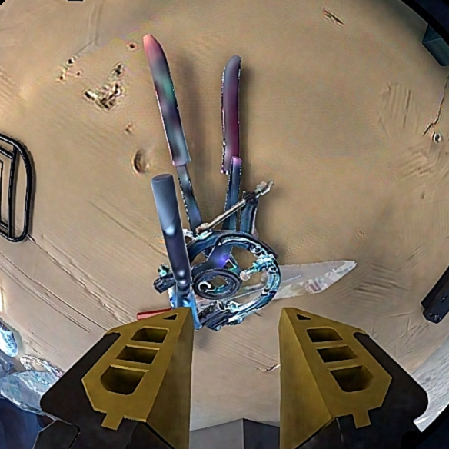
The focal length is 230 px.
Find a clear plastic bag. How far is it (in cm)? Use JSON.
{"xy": [32, 390], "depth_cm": 40.5}
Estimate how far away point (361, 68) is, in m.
0.13
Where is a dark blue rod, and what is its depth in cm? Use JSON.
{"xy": [166, 200], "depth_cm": 15.0}
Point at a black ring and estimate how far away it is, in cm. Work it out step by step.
Position in the image: (196, 288)
Edge pixels: (192, 284), (241, 284)
Size in pixels = 241 − 192 = 49 px
True size ≈ 4.6 cm
Depth = focal length × true size ÷ size in pixels = 230 × 4.6 ÷ 49 = 21.6 cm
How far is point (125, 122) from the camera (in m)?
0.17
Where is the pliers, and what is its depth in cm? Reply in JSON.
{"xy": [184, 177], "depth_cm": 17.3}
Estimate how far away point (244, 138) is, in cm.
17.3
